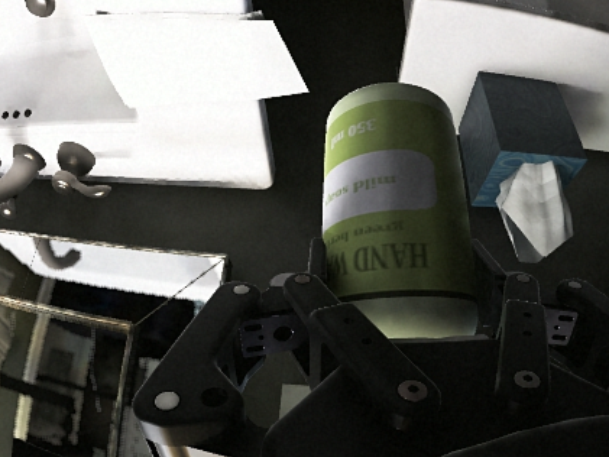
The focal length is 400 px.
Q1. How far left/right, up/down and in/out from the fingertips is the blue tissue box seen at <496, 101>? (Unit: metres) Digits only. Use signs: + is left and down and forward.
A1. [-0.163, -0.053, +0.276]

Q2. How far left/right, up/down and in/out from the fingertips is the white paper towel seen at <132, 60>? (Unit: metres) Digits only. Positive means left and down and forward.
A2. [+0.213, -0.103, +0.197]

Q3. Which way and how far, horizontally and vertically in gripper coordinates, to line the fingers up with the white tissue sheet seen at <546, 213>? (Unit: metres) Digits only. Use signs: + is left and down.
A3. [-0.199, +0.056]

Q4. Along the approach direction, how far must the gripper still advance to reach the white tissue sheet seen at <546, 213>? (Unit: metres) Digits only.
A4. 0.198

